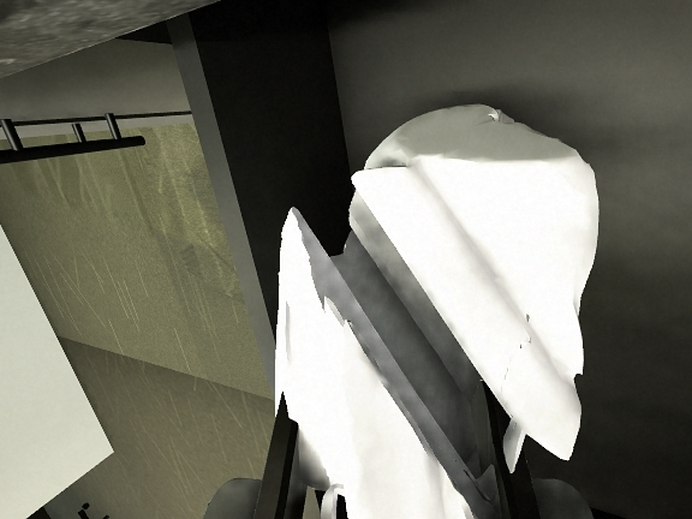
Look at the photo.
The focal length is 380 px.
<question>Are the camera and the spot at (x=554, y=201) separated by more than 60 mm? Answer yes or no.</question>
<answer>yes</answer>
<question>Tell me the distance from the viewpoint to the spot at (x=681, y=452).</question>
<answer>about 176 mm</answer>
<question>How much more depth does the spot at (x=630, y=192) have than the crumpled white paper at (x=435, y=245)?</question>
<answer>about 59 mm</answer>
<question>ok so the spot at (x=333, y=451) and the spot at (x=254, y=10), which one is further away from the camera in this shot</question>
<answer>the spot at (x=254, y=10)</answer>
<question>How far into the scene is the spot at (x=311, y=495), counting from the camera?</question>
<answer>about 213 mm</answer>
<question>Can you tell if the spot at (x=308, y=118) is more than 78 mm away from the camera? Answer yes or no.</question>
<answer>yes</answer>
